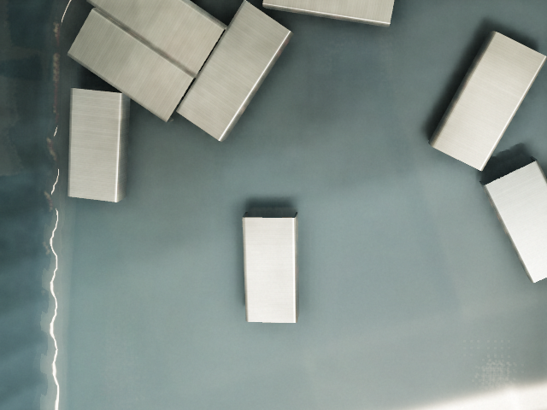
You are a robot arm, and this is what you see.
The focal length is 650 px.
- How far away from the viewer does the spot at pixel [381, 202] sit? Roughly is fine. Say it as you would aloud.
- sixteen centimetres
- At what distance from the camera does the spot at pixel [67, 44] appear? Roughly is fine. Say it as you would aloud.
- sixteen centimetres
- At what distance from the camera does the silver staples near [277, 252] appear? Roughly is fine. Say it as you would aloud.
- sixteen centimetres
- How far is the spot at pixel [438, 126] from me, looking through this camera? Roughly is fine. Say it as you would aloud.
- fifteen centimetres
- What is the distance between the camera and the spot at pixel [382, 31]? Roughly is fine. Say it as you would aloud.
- fifteen centimetres
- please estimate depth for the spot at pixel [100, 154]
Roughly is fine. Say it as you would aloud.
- sixteen centimetres
